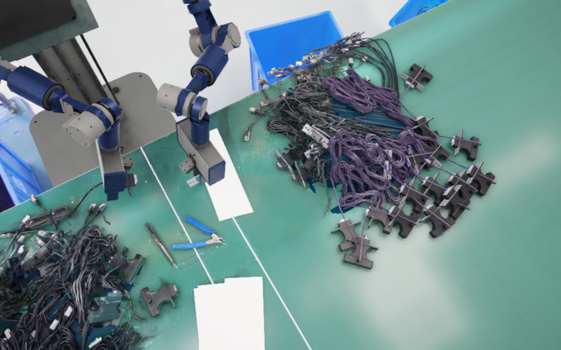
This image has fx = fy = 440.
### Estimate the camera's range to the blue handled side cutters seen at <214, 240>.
1170 millimeters.

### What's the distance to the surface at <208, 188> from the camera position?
1242 millimeters.

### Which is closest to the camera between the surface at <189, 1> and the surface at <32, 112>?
The surface at <189, 1>.

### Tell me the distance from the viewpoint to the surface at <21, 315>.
1022 millimeters.

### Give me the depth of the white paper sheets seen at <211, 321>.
1086 millimeters.

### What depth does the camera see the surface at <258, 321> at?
1087 millimeters.

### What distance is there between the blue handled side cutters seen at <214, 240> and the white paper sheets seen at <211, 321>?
205 millimeters.

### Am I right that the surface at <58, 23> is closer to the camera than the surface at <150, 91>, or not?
Yes.

